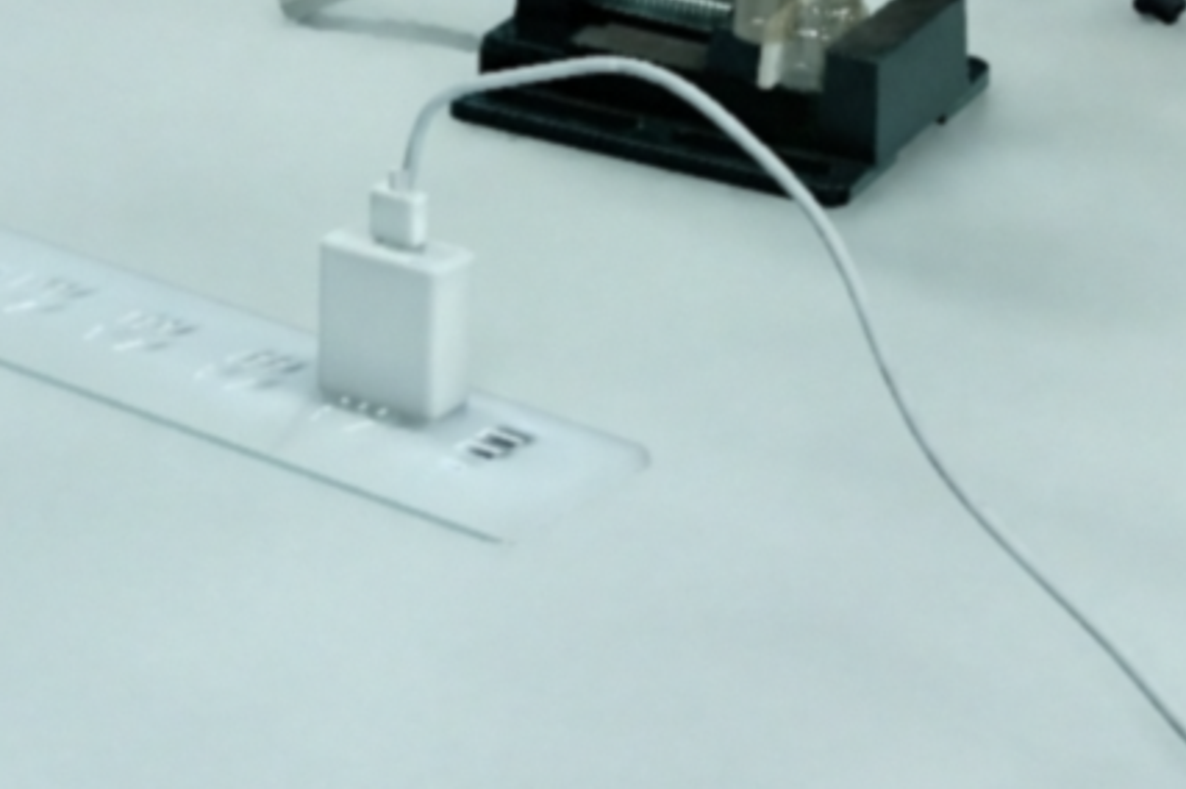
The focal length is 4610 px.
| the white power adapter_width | 0.05 m. |
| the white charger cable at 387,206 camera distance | 1.34 m. |
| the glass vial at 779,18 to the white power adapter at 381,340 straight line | 0.19 m. |
